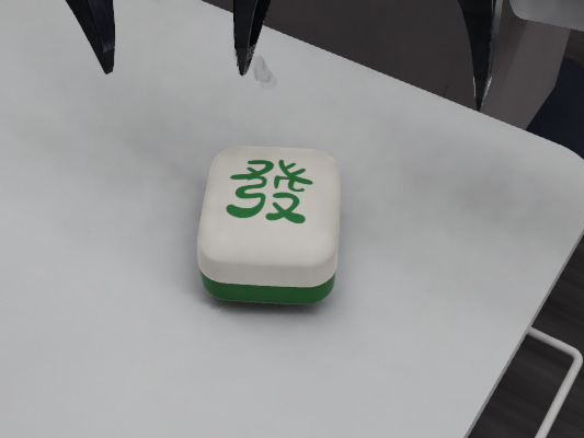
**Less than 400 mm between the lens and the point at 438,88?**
Nope.

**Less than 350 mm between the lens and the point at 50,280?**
Nope.

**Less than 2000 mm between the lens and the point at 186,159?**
Yep.

